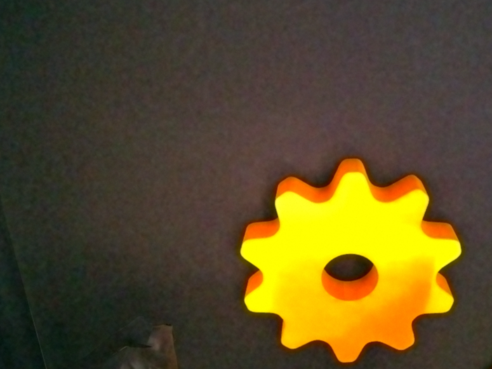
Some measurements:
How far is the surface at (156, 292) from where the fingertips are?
The distance from the fingertips to the surface at (156, 292) is 6.1cm.
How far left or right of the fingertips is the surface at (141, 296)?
The lateral move that lines the hand up with the surface at (141, 296) is 5.2cm to the left.
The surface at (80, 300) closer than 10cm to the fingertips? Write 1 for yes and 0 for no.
1
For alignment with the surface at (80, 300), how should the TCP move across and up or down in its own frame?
The sideways and vertical offset from the gripper's axis to the surface at (80, 300) is 6.9cm to the left and 1.8cm down.
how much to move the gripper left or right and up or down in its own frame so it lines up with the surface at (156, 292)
The in-plane displacement from the gripper axis to the surface at (156, 292) amounts to 4.8cm to the left and 1.5cm down.
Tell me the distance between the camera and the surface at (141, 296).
The image puts the surface at (141, 296) at a depth of 13.0cm.
